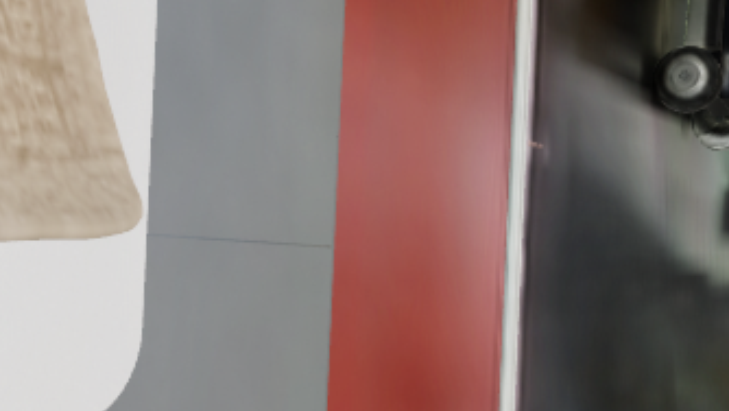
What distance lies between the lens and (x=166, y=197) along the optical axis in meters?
1.852

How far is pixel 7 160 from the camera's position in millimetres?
251

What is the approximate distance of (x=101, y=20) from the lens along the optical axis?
21.29 inches

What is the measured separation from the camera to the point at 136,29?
1.839 ft

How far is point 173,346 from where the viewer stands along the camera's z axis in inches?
73.80

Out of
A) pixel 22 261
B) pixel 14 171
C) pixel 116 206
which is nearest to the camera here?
pixel 14 171

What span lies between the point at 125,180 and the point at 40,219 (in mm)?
32

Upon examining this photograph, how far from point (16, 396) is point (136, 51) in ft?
0.525

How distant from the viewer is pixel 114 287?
1.812 feet

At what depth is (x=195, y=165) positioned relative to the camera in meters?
1.910

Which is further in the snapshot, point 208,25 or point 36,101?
point 208,25

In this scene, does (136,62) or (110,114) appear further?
(136,62)

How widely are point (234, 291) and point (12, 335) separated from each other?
151.3cm

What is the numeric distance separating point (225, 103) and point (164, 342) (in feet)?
1.268

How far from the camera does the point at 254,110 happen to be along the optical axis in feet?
6.707

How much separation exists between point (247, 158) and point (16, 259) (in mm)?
1534

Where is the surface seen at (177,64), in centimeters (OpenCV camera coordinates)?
(-27.6, -20.8, 186.6)

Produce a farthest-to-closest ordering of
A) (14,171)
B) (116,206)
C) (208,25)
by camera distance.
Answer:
(208,25) > (116,206) > (14,171)

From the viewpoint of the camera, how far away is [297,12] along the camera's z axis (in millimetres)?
2152

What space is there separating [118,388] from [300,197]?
162.0cm

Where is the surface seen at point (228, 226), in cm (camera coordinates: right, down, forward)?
(-21.6, 3.3, 198.9)

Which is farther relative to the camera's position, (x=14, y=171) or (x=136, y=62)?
(x=136, y=62)

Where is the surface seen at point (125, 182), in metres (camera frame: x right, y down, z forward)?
(-0.053, -0.005, 0.280)
